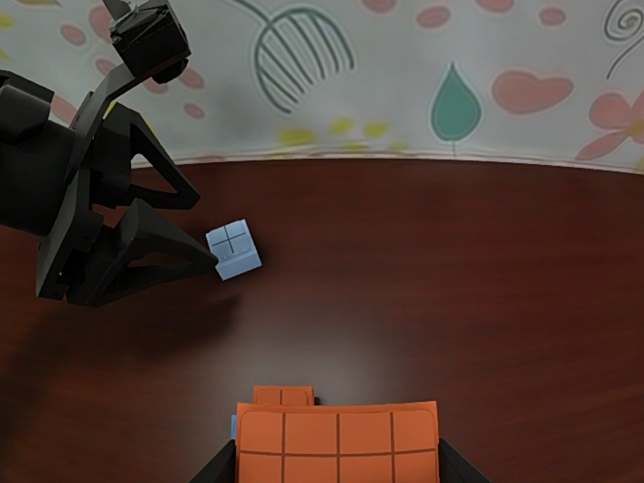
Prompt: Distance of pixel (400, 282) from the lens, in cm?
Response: 25.3 cm

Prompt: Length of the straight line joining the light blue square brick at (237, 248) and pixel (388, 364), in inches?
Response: 5.1 in

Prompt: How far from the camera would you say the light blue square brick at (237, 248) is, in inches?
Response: 9.7 in

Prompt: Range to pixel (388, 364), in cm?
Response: 22.3 cm

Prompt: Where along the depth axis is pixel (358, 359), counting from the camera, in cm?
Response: 22.5 cm

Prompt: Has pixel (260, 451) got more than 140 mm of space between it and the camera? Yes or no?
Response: No

